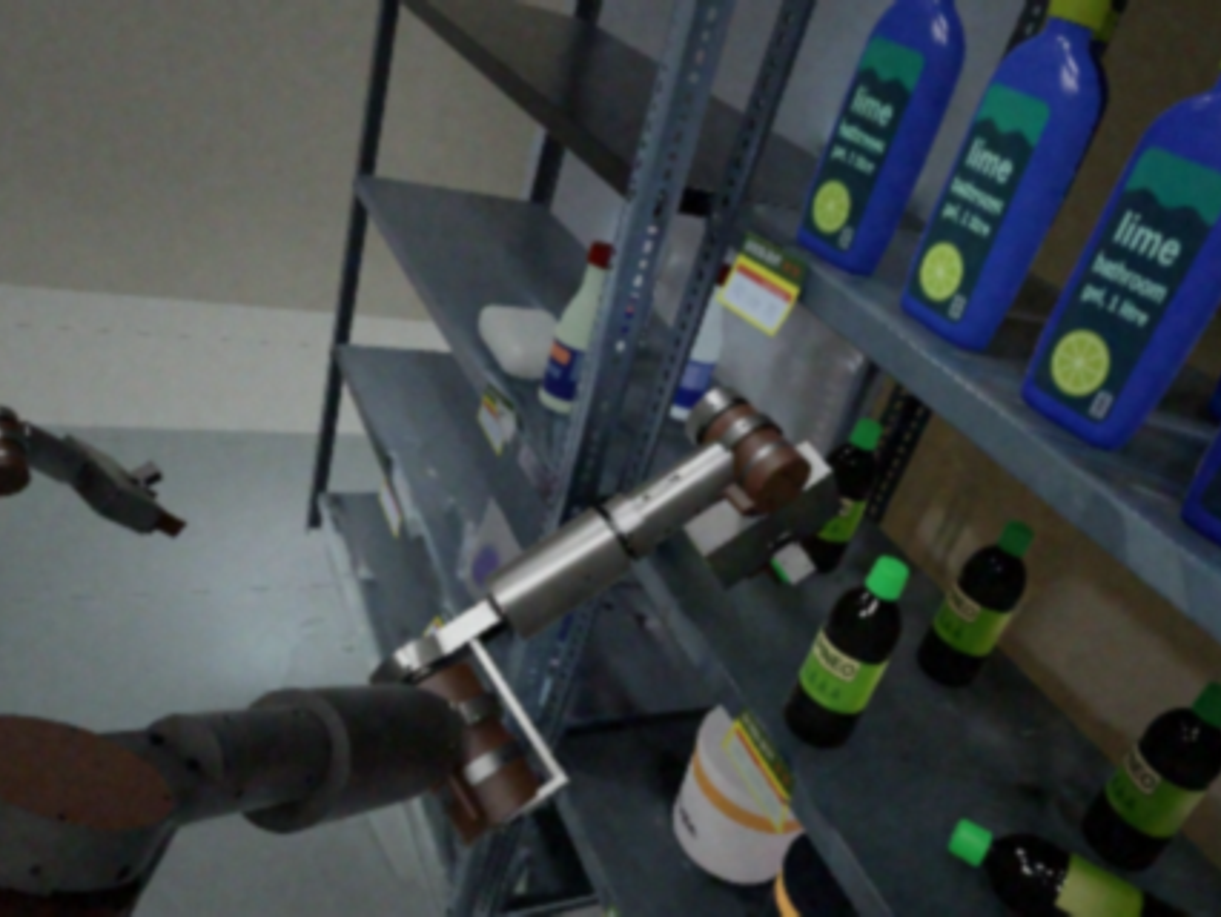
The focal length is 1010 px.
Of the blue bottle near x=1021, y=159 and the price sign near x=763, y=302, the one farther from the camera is the price sign.
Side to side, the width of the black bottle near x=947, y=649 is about 6.3 cm.
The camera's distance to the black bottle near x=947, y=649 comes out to 105.8 cm.
